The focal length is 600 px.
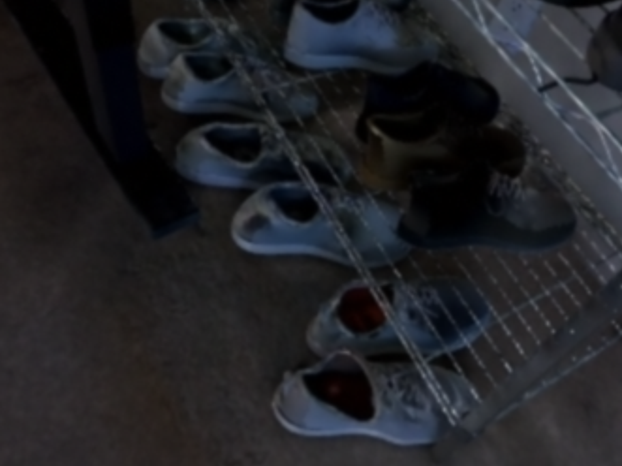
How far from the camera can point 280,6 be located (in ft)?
3.254

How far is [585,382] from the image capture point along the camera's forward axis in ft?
2.909

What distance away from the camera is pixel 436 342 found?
0.854 metres

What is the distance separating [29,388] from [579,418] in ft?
2.467

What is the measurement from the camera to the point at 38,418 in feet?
2.597

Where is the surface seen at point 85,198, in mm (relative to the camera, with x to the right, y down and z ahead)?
(-340, -55, 967)

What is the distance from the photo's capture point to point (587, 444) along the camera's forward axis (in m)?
0.836

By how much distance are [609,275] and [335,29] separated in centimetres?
60.8

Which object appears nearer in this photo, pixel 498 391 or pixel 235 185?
pixel 498 391

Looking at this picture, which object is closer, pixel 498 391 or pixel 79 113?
pixel 498 391

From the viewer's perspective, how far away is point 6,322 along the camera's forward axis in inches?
33.53

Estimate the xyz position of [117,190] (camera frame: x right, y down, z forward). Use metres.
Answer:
(-0.298, -0.068, 0.981)

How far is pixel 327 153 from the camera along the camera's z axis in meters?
0.991

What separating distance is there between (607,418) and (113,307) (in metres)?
0.735

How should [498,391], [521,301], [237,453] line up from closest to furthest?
[498,391] < [237,453] < [521,301]

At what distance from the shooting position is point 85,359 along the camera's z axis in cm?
83.5

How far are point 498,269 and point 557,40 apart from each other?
384 millimetres
